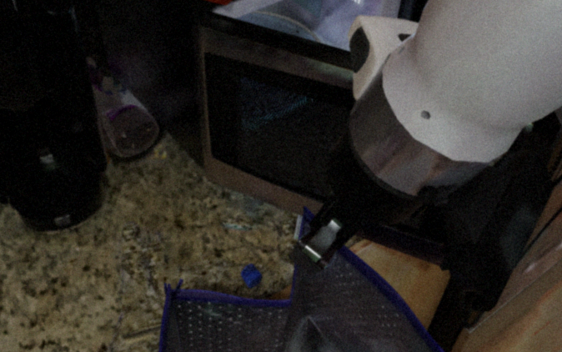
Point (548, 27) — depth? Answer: Approx. 24.7 cm.
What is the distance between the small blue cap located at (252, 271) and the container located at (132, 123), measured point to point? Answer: Approx. 30.7 cm.
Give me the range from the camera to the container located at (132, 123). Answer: Approx. 89.8 cm.
